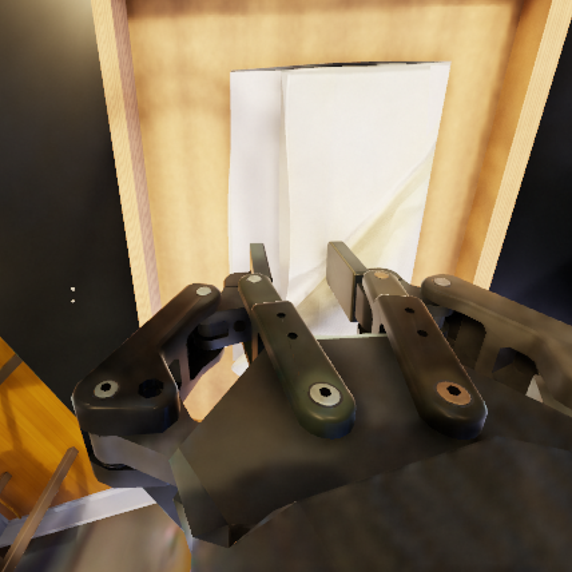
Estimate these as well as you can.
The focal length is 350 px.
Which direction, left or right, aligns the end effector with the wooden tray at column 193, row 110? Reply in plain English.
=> For the wooden tray at column 193, row 110, it's left.
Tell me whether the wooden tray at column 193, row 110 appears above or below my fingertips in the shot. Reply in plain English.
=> In the shot, the wooden tray at column 193, row 110 is above the fingertips.
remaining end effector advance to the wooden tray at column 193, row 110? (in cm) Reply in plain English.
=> About 2.6 cm along the axis.
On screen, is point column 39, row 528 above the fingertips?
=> No.
